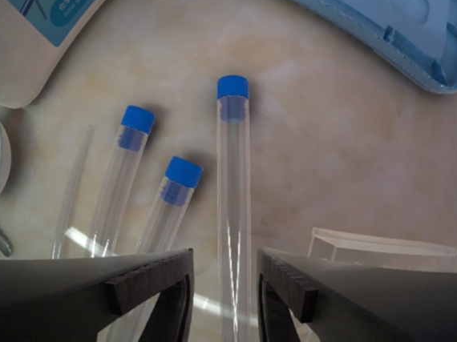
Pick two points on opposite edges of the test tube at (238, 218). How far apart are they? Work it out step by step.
Physical span ≈ 1.4 cm
Edges: (218, 218), (250, 218)
Apparent span = 250 − 218 = 32 px
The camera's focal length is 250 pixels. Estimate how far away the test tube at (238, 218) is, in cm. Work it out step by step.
Distance = focal length × physical span ÷ apparent span = 250 × 1.4 ÷ 32 = 10.9 cm
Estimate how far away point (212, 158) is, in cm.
12.3
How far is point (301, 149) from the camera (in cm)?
12.4
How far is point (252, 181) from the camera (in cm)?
12.1
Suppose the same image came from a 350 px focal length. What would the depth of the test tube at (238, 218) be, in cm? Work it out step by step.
Distance = focal length × physical span ÷ apparent span = 350 × 1.4 ÷ 32 = 15.3 cm
